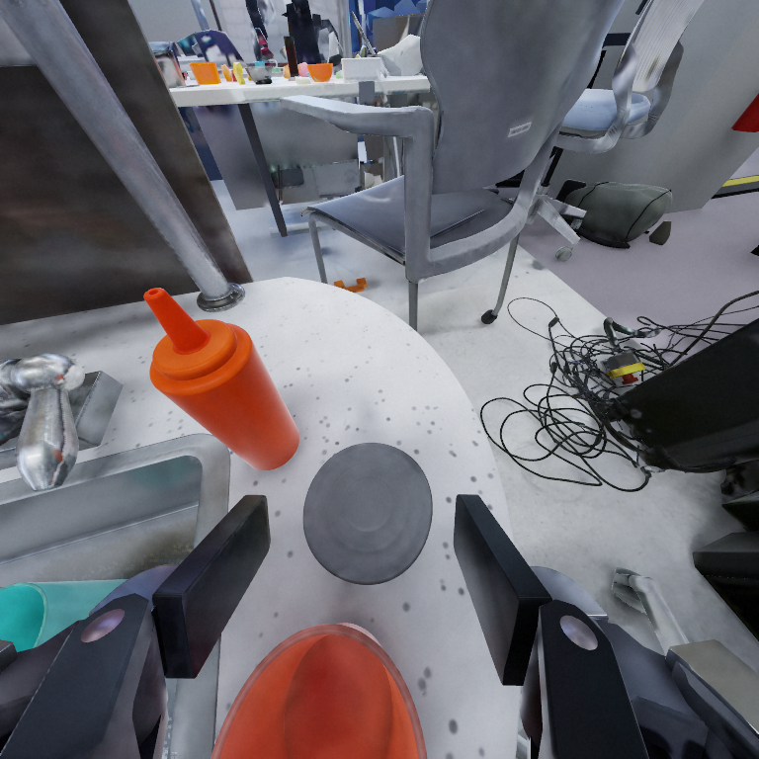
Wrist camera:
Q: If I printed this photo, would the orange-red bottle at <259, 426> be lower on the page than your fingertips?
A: no
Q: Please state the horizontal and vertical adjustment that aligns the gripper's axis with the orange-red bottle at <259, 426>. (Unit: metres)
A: left by 0.048m and up by 0.027m
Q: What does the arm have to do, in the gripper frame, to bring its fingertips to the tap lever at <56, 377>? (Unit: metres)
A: left by 0.171m, up by 0.046m and forward by 0.047m
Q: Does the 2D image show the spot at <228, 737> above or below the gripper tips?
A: below
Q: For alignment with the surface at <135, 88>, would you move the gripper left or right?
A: left
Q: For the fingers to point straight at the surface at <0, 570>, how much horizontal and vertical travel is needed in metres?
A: left by 0.265m and down by 0.097m
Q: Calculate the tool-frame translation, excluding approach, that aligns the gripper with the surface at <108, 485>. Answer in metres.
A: left by 0.164m and down by 0.024m
